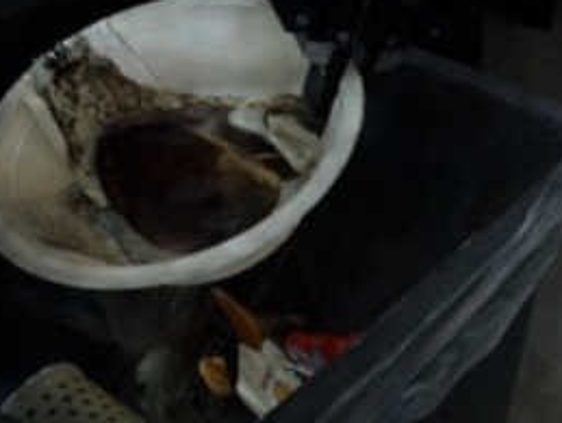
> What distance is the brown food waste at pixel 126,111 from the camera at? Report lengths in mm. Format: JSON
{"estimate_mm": 393}
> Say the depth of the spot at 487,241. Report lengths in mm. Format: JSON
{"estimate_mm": 387}
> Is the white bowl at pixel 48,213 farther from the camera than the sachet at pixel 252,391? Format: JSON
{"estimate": false}
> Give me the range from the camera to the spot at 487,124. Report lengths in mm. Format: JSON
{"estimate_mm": 513}
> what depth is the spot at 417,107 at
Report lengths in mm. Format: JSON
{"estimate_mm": 545}
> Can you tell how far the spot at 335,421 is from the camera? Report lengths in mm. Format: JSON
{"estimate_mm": 314}
